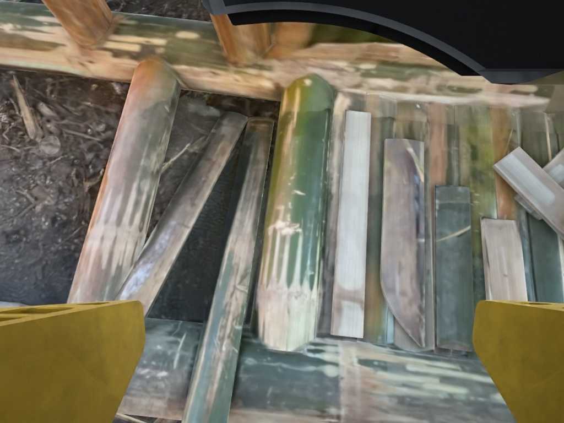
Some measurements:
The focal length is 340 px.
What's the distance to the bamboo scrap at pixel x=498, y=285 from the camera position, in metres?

0.438 m

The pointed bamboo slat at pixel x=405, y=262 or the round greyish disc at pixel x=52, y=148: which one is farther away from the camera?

The round greyish disc

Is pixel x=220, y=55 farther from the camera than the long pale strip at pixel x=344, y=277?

Yes

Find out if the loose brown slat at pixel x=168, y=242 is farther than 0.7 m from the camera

No

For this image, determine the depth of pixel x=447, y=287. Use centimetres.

43.6 cm

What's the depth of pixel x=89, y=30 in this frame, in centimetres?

51.5 cm

